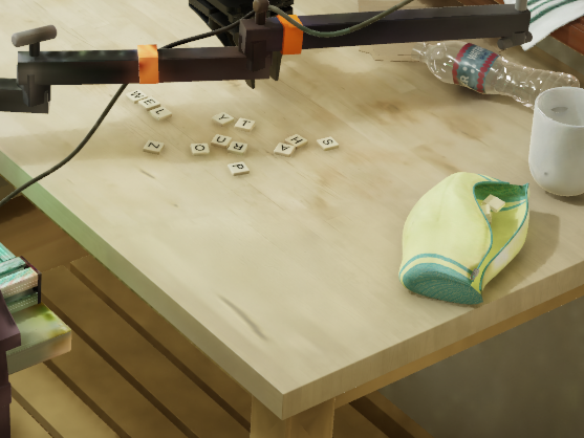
The yellow pencil case — how wide is it in reality?
12 cm

